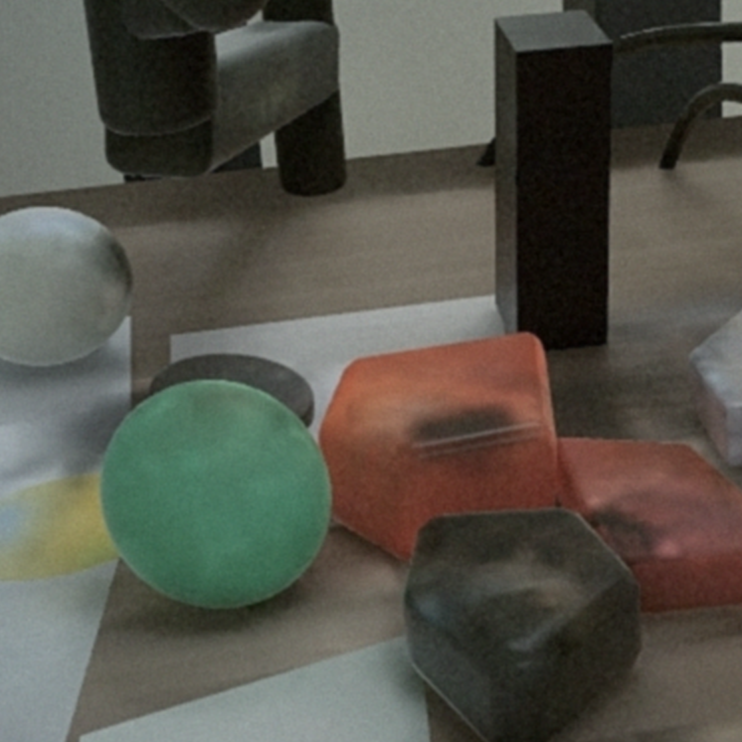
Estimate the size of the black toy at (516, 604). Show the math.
Actual size ≈ 6.7 cm
Endpoints: (430, 684), (595, 533)
Size in the image = √((595 - 430)² + (684 - 533)²) = 224 px
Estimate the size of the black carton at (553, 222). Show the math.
Actual size ≈ 13.5 cm
Endpoints: (553, 12), (553, 350)
Size in the image = 350 - 12 = 338 px
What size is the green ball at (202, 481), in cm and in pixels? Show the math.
Actual size ≈ 7.1 cm
Endpoints: (132, 411), (298, 577)
Size in the image = √((298 - 132)² + (577 - 411)²) = 235 px
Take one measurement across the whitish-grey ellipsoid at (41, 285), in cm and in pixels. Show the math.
Actual size ≈ 6.3 cm
Endpoints: (41, 207), (41, 366)
Size in the image = 366 - 207 = 159 px
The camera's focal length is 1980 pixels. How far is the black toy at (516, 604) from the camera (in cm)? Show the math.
Depth = focal length · actual size / size in the image = 1980 · 6.7 / 224 = 59.2 cm
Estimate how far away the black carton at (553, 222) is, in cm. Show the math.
Depth = focal length · actual size / size in the image = 1980 · 13.5 / 338 = 79.1 cm
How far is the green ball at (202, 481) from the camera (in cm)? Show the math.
Depth = focal length · actual size / size in the image = 1980 · 7.1 / 235 = 59.8 cm
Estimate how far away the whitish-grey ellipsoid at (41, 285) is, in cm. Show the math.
Depth = focal length · actual size / size in the image = 1980 · 6.3 / 159 = 78.5 cm
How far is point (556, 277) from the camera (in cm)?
78.7
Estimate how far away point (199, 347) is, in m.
0.815
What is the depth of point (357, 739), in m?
0.552
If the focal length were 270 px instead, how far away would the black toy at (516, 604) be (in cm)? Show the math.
Depth = focal length · actual size / size in the image = 270 · 6.7 / 224 = 8.1 cm
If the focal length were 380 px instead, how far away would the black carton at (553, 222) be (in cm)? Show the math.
Depth = focal length · actual size / size in the image = 380 · 13.5 / 338 = 15.2 cm
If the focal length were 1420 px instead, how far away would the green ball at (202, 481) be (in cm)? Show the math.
Depth = focal length · actual size / size in the image = 1420 · 7.1 / 235 = 42.9 cm
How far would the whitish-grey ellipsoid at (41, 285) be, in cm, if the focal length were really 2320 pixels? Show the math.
Depth = focal length · actual size / size in the image = 2320 · 6.3 / 159 = 91.9 cm
